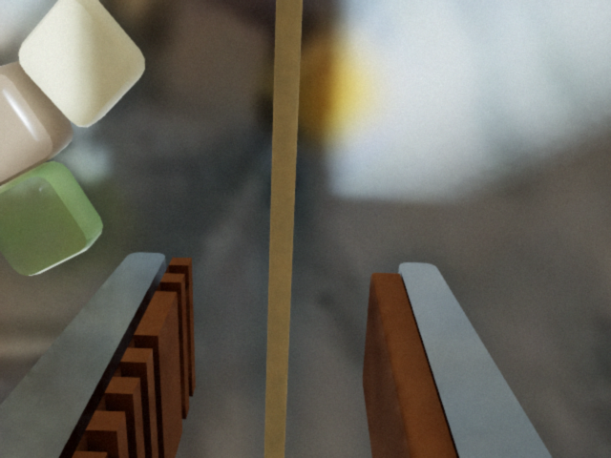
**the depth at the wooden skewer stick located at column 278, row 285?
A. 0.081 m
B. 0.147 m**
A. 0.081 m

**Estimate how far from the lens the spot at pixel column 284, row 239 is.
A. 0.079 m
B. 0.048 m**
A. 0.079 m

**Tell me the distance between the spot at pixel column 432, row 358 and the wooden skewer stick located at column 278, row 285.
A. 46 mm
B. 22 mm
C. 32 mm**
C. 32 mm

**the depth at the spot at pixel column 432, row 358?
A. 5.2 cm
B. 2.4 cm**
A. 5.2 cm

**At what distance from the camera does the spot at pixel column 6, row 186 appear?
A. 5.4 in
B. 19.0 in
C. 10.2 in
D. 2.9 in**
D. 2.9 in

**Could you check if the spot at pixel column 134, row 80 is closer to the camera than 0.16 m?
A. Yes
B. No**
A. Yes

